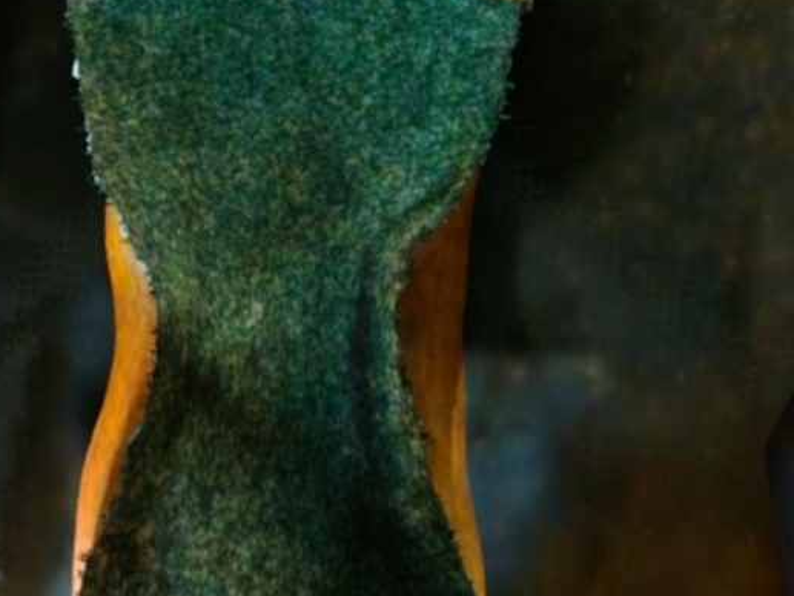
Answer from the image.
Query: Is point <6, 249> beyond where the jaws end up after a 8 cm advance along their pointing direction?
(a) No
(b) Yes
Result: a
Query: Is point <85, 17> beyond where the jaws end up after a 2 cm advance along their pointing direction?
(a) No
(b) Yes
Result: b
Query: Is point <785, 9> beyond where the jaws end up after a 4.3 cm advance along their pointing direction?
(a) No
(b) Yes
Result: b
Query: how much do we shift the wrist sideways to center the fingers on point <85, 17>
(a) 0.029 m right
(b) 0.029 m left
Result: b
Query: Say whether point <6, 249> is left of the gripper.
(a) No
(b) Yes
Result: b
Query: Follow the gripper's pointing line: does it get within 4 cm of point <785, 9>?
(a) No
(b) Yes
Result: a
